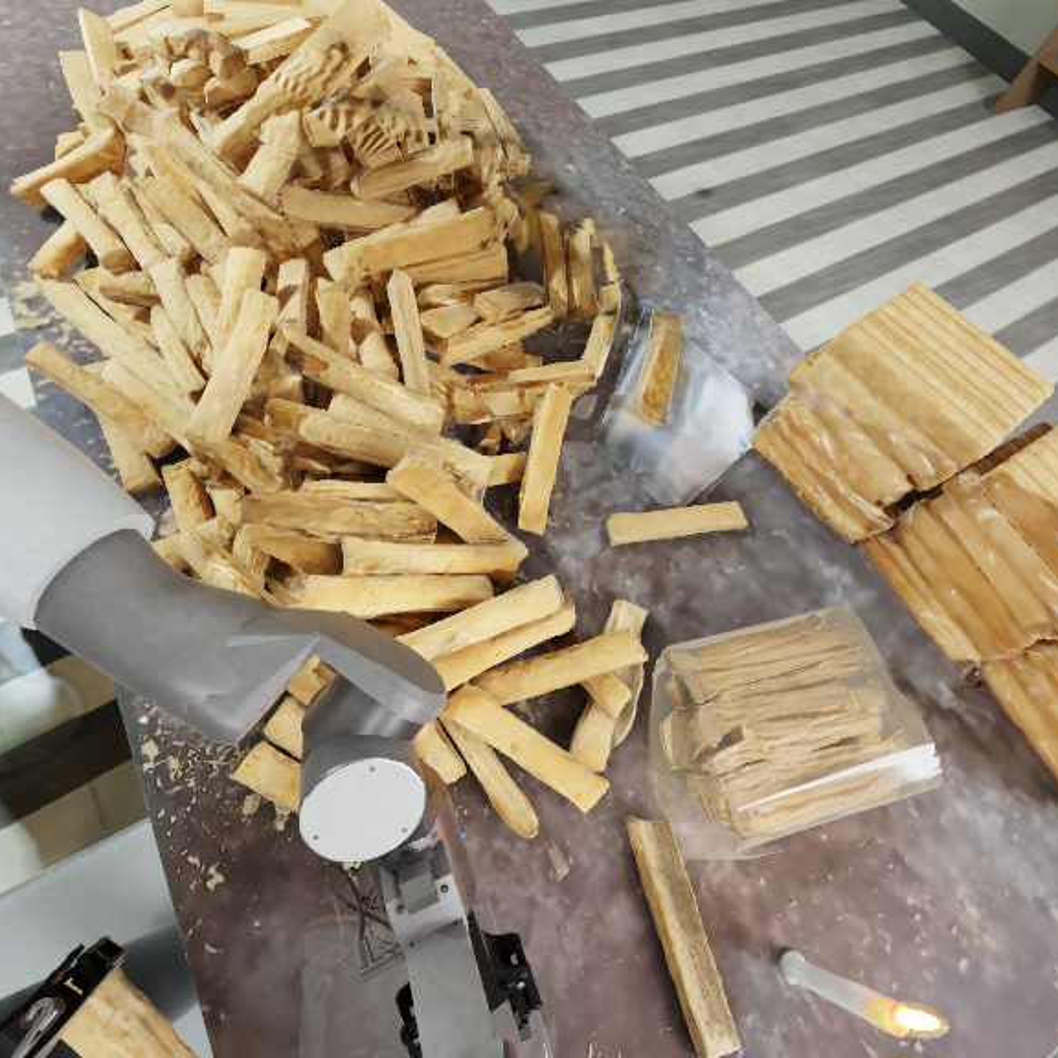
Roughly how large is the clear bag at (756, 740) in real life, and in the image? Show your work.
Actual size ≈ 27.1 cm
Edges: (648, 766), (912, 703)
Apparent size = √((912 − 648)² + (766 − 703)²) = 271 px
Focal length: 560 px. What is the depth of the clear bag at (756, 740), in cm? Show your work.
Depth = focal length × actual size / apparent size = 560 × 27.1 / 271 = 56.0 cm
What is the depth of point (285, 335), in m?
0.57
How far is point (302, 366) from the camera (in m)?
0.58
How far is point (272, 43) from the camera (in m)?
0.68
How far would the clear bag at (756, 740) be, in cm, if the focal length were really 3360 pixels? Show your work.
Depth = focal length × actual size / apparent size = 3360 × 27.1 / 271 = 336.0 cm
